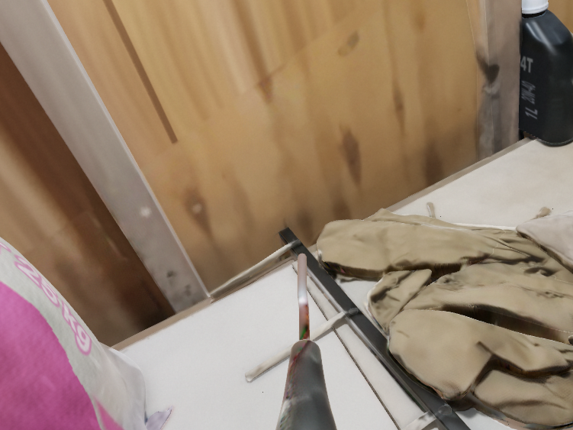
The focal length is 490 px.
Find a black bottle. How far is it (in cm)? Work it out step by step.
Location: (548, 72)
Edges: (547, 142), (552, 13)
Size in pixels = √((552 − 547)² + (142 − 13)²) = 129 px
Physical size ≈ 20.0 cm
Distance = focal length × physical size / size in pixels = 490 × 20.0 / 129 = 76.0 cm
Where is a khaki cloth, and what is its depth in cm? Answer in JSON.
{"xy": [510, 347], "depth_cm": 48.5}
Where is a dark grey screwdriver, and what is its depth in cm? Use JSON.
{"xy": [310, 410], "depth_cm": 19.1}
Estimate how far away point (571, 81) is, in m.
0.74
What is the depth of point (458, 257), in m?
0.60
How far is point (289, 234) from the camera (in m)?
0.77
